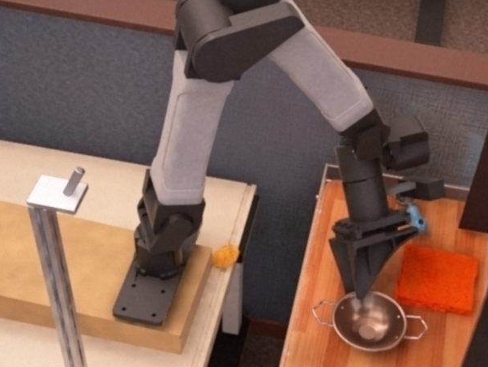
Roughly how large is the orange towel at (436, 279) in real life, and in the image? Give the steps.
Physical span ≈ 10.8 cm
Edges: (399, 272), (474, 287)
Span in pixels = √((474 − 399)² + (287 − 272)²) = 76 px
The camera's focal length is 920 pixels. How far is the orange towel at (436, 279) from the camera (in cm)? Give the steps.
Distance from the camera = focal length × physical span ÷ span in pixels = 920 × 10.8 ÷ 76 = 130.7 cm
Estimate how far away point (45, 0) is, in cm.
131.7
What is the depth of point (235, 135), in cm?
144.4
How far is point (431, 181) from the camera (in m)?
1.25
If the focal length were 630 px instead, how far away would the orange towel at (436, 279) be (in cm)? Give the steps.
Distance from the camera = focal length × physical span ÷ span in pixels = 630 × 10.8 ÷ 76 = 89.5 cm
